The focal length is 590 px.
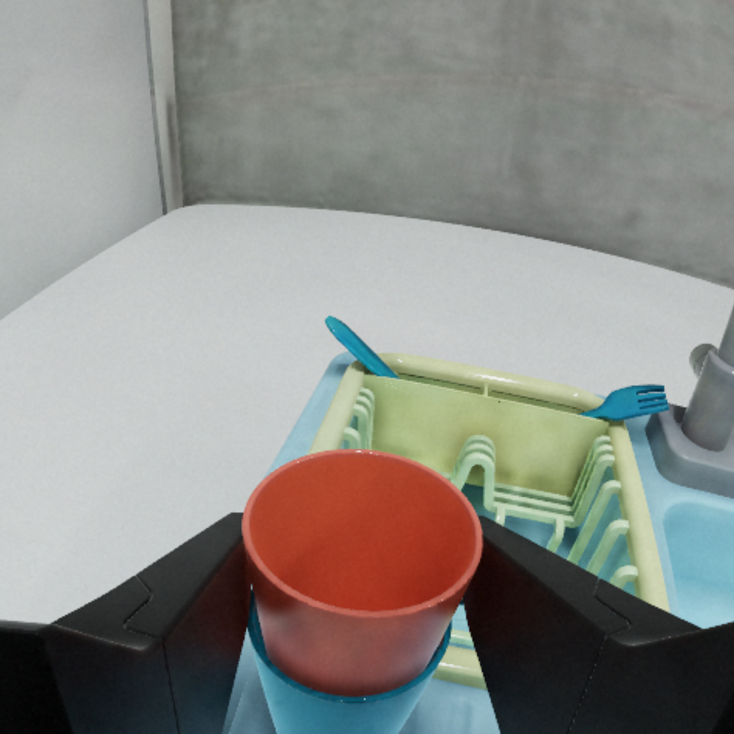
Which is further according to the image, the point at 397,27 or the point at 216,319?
the point at 397,27

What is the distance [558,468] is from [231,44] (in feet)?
2.93

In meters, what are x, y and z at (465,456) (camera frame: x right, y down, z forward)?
(0.046, 0.041, 0.272)

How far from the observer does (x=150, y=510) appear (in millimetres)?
338

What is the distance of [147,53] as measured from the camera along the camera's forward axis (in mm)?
814

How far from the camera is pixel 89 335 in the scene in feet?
1.80

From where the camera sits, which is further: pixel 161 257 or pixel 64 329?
pixel 161 257

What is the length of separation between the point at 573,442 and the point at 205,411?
27.6cm

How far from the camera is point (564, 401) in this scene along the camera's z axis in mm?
292

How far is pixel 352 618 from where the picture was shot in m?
0.08

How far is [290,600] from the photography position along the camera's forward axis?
80 mm

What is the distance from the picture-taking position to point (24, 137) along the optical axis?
23.08 inches

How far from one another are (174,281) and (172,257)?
9.3 cm

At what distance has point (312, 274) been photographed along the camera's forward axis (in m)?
0.70

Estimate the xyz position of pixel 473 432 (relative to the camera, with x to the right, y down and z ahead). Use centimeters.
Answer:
(5.2, 3.1, 28.5)

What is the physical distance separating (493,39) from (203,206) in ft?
1.84

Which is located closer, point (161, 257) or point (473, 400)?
point (473, 400)
